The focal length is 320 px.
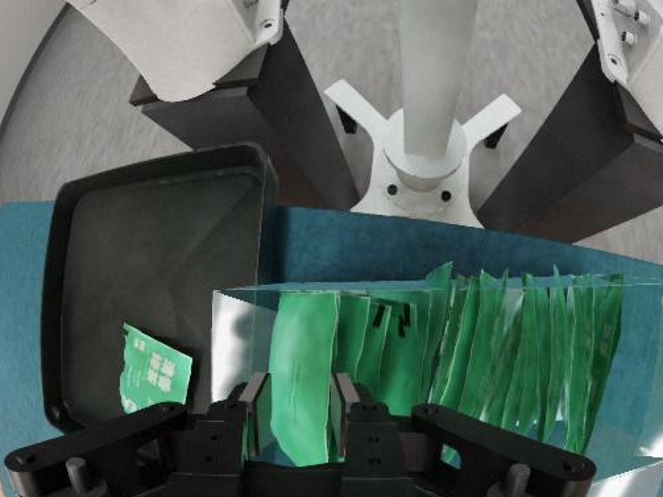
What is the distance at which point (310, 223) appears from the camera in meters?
0.230

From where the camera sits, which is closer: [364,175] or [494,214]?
[494,214]

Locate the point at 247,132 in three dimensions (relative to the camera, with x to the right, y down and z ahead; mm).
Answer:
(-95, -134, 345)

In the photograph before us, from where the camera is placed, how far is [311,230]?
229mm

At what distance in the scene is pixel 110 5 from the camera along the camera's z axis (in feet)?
0.501

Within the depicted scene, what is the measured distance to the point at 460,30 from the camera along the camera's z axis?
0.270 meters

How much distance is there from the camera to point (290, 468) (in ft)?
0.193

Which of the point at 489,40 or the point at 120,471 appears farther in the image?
the point at 489,40

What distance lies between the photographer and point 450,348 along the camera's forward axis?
0.124m

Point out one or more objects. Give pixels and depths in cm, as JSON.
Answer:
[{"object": "green sachet", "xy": [530, 309], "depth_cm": 12.4}]

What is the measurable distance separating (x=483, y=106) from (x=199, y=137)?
37.95 inches

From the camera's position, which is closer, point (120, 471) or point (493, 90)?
point (120, 471)

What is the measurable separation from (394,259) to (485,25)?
1.353 m

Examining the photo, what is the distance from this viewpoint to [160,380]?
218 mm

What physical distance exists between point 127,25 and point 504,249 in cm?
33.1

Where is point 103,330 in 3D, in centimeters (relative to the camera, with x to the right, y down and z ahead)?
(-22.5, 7.8, 25.5)

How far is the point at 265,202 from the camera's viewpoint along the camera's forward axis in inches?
8.15

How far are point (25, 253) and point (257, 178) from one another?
394 mm
